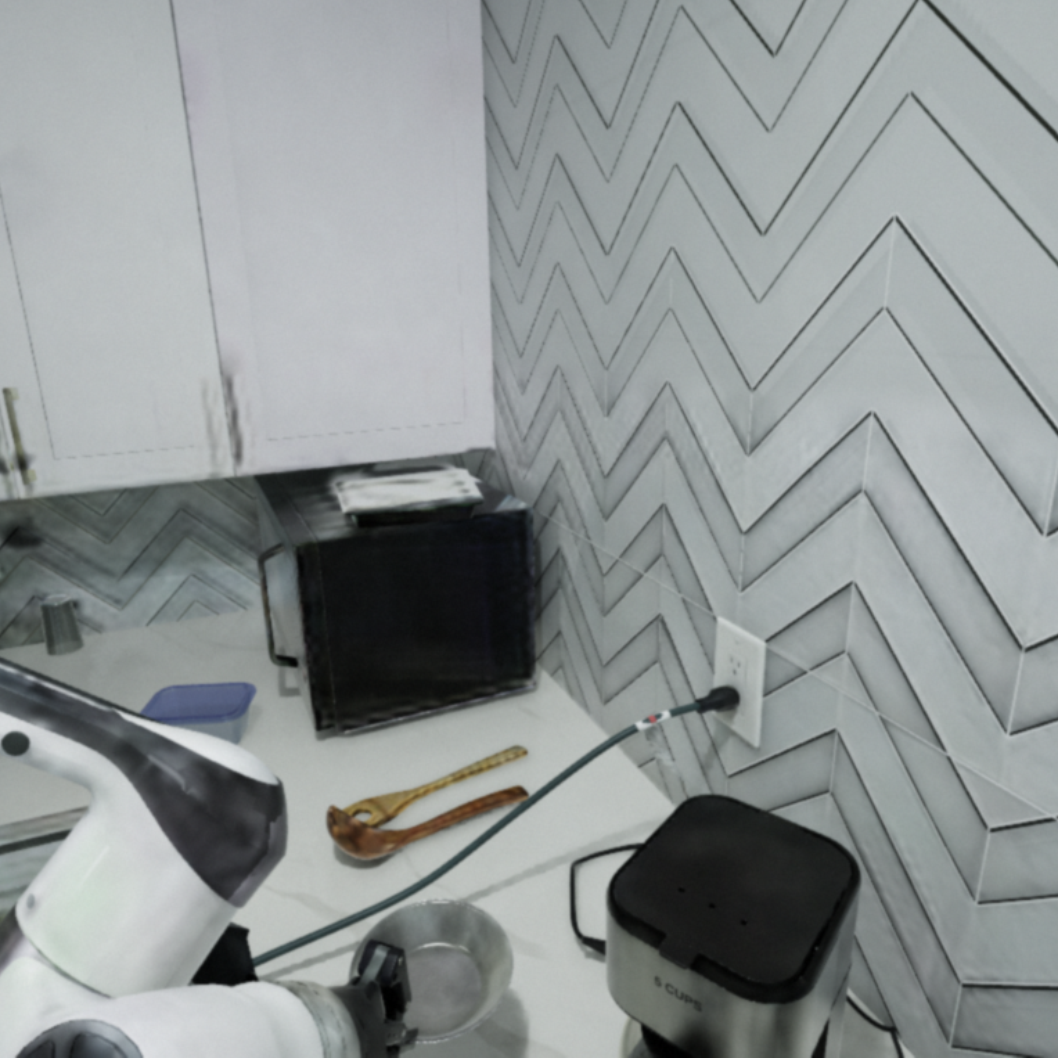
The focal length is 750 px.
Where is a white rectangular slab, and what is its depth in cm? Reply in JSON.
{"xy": [418, 490], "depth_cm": 119.9}
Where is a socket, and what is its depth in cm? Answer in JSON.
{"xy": [733, 669], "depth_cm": 82.0}
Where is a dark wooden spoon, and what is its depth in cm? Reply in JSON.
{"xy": [367, 841], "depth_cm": 93.3}
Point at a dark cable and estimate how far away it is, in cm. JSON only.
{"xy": [269, 956], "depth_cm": 73.5}
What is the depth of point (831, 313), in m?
0.638
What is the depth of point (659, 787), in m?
1.024
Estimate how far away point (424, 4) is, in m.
1.215
